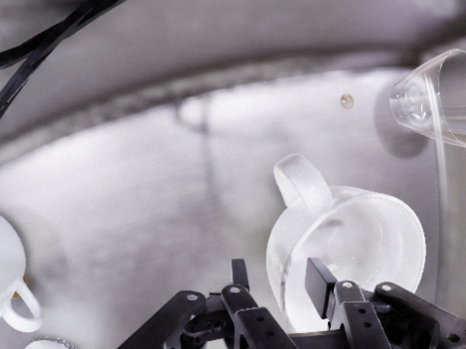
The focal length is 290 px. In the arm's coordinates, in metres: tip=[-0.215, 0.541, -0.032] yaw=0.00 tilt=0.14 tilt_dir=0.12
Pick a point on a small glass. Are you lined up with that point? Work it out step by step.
Small glass: at (428, 92)
Going straight down, the gripper lands at: (250, 240)
Offset right in the picture ≈ 0.109 m
Offset up in the picture ≈ 0.120 m
Picture right, in the arm's axes = (cos(yaw), sin(yaw)) = (cos(0.00), sin(0.00)) = (1.000, 0.000)
Picture up, in the arm's axes = (-sin(yaw), cos(yaw)) = (0.000, 1.000)
Move = offset right × picture right + offset up × picture up = 0.109 × (1.000, 0.000) + 0.120 × (0.000, 1.000) = (0.109, 0.120) m
Goal = tip + move = (-0.215, 0.541) + (0.109, 0.120) = (-0.106, 0.661) m
Distance to move = √(0.109² + 0.120²) = 0.162 m
Lined up (within 0.02 m)? 0.162 ≥ 0.02, so no
